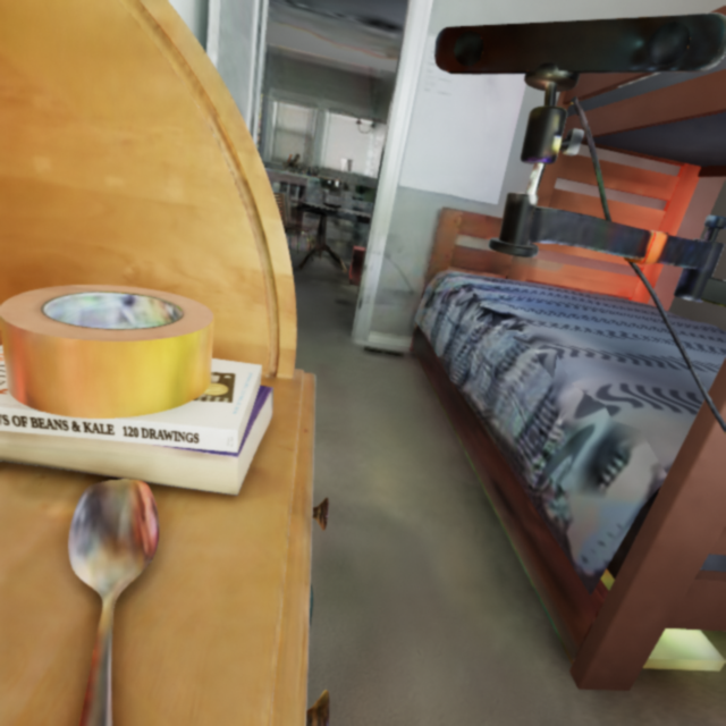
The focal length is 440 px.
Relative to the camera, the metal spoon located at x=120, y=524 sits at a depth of 23 cm.
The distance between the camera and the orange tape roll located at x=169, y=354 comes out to 26 cm.
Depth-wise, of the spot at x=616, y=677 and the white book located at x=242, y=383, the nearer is the white book located at x=242, y=383.
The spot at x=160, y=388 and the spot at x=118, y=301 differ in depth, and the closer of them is the spot at x=160, y=388.
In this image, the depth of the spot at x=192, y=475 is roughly 27 cm.
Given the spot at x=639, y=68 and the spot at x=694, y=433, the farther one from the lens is the spot at x=694, y=433.
